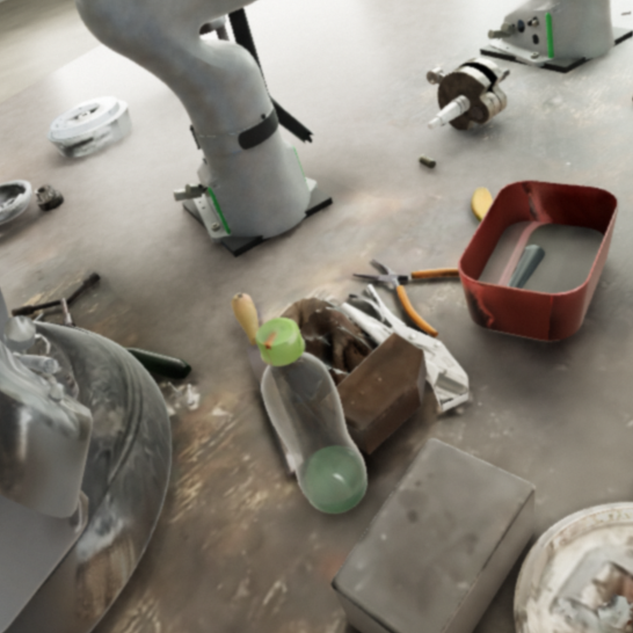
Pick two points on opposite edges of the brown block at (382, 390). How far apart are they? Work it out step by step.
Physical size ≈ 6.7 cm
Opposite edges: (358, 365), (408, 417)
Apparent size = sqrt((408 - 358)^2 + (417 - 365)^2) = 72 px
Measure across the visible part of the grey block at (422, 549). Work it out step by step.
Physical size ≈ 10.1 cm
Opposite edges: (373, 519), (494, 594)
Apparent size = sqrt((494 - 373)^2 + (594 - 519)^2) = 142 px
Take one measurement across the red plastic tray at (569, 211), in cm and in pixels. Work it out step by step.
Physical size ≈ 13.2 cm
Opposite edges: (469, 241), (601, 271)
Apparent size = sqrt((601 - 469)^2 + (271 - 241)^2) = 135 px
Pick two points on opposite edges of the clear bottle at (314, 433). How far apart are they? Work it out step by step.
Physical size ≈ 4.9 cm
Opposite edges: (286, 445), (345, 422)
Apparent size = sqrt((345 - 286)^2 + (445 - 422)^2) = 63 px
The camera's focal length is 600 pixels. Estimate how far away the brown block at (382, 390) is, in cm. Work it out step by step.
Depth = focal length * physical size / apparent size = 600 * 6.7 / 72 = 55.8 cm
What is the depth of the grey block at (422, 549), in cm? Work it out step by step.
Depth = focal length * physical size / apparent size = 600 * 10.1 / 142 = 42.7 cm
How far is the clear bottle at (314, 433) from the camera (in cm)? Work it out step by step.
Depth = focal length * physical size / apparent size = 600 * 4.9 / 63 = 46.7 cm
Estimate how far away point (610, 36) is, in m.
1.038
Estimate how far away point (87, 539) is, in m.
0.466
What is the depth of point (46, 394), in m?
0.372
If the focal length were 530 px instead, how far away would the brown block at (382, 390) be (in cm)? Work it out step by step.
Depth = focal length * physical size / apparent size = 530 * 6.7 / 72 = 49.3 cm
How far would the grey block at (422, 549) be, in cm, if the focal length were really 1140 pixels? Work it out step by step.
Depth = focal length * physical size / apparent size = 1140 * 10.1 / 142 = 81.1 cm
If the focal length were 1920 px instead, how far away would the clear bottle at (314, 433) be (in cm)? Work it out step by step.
Depth = focal length * physical size / apparent size = 1920 * 4.9 / 63 = 149.3 cm
